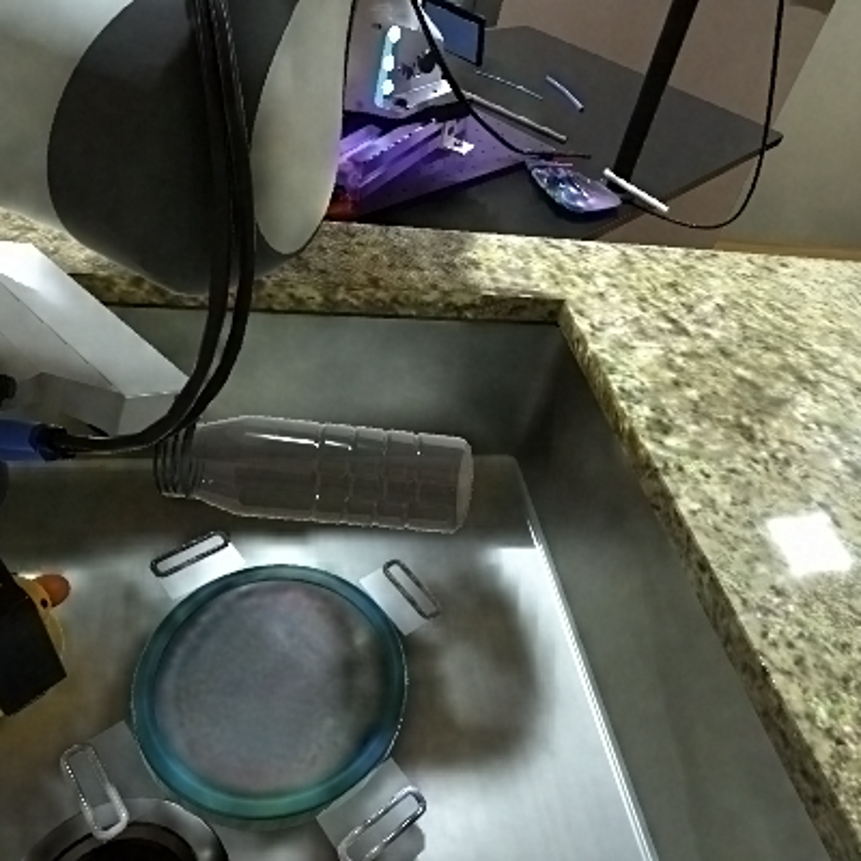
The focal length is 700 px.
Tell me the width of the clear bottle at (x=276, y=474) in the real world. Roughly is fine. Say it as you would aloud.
seven centimetres
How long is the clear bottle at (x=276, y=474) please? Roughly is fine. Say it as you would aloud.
twenty centimetres
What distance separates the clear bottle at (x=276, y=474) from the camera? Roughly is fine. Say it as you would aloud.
forty-five centimetres
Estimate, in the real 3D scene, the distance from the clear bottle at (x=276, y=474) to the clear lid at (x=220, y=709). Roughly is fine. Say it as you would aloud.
fourteen centimetres
